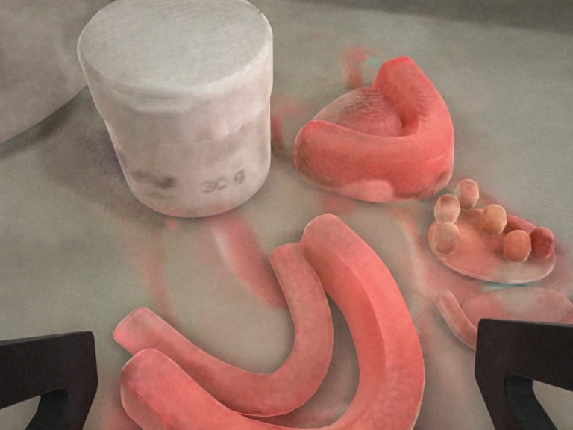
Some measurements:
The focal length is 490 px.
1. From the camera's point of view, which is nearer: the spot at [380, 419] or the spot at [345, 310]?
The spot at [380, 419] is in front.
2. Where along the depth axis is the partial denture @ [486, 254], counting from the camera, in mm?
Maybe 139 mm.
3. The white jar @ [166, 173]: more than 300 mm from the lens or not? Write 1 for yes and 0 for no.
0
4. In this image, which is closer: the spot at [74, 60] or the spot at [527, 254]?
The closer one is the spot at [527, 254].
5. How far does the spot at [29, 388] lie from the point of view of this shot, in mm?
Maybe 84 mm.
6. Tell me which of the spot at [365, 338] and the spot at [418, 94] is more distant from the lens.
Probably the spot at [418, 94].
